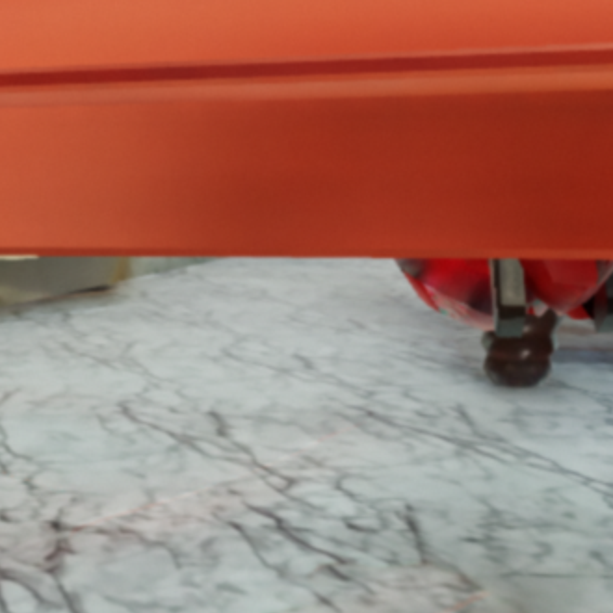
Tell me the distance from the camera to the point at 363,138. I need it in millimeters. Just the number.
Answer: 114
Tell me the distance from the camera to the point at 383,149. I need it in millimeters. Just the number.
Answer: 114
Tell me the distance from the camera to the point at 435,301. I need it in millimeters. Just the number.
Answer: 292
